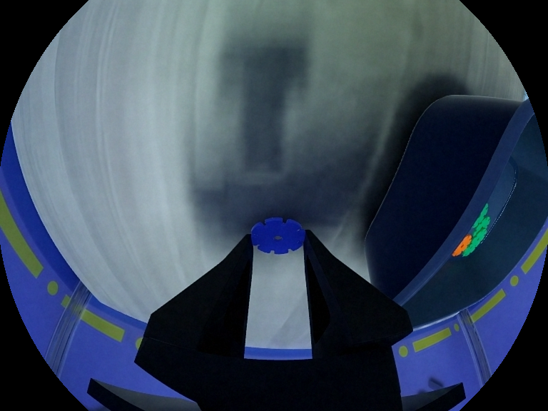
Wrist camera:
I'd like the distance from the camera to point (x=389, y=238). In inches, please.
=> Looks like 3.6 inches.
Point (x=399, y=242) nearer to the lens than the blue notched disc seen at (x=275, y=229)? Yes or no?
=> Yes.
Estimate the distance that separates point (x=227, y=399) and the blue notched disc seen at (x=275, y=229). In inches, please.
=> It comes to 3.3 inches.
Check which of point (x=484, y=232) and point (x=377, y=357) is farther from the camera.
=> Point (x=484, y=232) is more distant.
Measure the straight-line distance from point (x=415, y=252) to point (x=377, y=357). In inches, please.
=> I get 2.1 inches.
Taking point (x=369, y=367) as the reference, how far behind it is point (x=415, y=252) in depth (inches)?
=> Around 1.4 inches, I think.
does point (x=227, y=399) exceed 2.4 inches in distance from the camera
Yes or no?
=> No.
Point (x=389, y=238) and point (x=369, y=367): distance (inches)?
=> Estimated: 3.0 inches.
